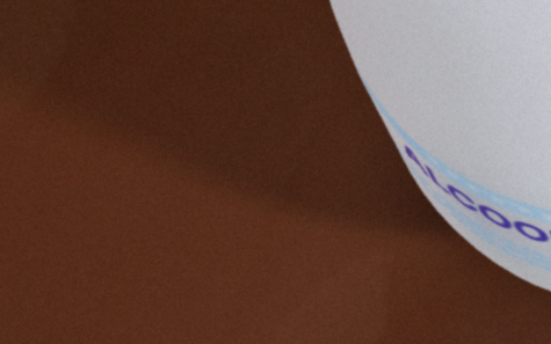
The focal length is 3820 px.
**Question:** I need to know which of the spot at pixel [92, 231] and the spot at pixel [499, 152] is farther from the camera.
**Answer:** The spot at pixel [92, 231]

**Question:** Which one is more distant from the lens: the spot at pixel [161, 9] or the spot at pixel [376, 34]?
**Answer:** The spot at pixel [161, 9]

**Question:** camera to the spot at pixel [403, 97] distance pls
[millimetres]
**Answer:** 507 millimeters

**Question:** So how far away from us is the spot at pixel [446, 94] in this picture (millimetres)?
**Answer:** 490 millimeters

**Question:** The spot at pixel [473, 307] — depth (millimetres)?
**Answer:** 617 millimeters

